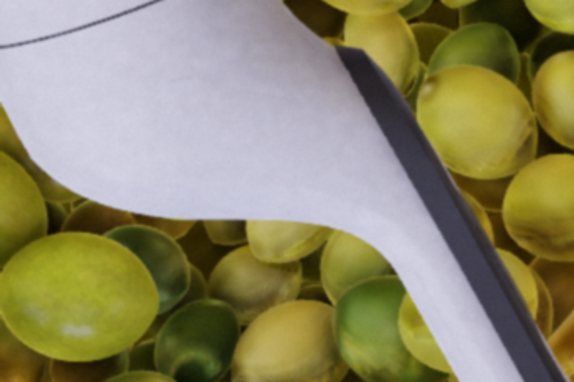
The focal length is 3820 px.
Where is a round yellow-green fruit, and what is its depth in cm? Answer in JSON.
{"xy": [68, 310], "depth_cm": 174.2}
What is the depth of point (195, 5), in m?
1.40
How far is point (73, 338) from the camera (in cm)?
174.8
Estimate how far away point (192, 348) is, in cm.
180.4
